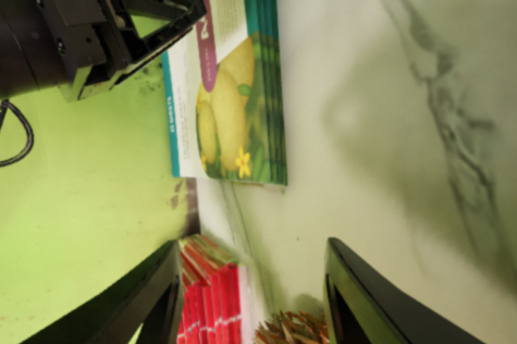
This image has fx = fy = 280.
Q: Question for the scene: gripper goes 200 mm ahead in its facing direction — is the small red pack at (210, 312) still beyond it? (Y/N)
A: N.
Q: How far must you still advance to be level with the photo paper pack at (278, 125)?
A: 156 mm.
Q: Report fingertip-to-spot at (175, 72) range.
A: 437 mm.
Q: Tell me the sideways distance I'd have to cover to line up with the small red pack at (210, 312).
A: Left by 54 mm.
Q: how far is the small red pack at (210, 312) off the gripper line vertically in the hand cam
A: Down by 242 mm.
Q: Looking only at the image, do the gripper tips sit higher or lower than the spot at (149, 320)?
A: Higher.
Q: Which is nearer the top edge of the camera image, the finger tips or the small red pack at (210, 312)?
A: The finger tips.
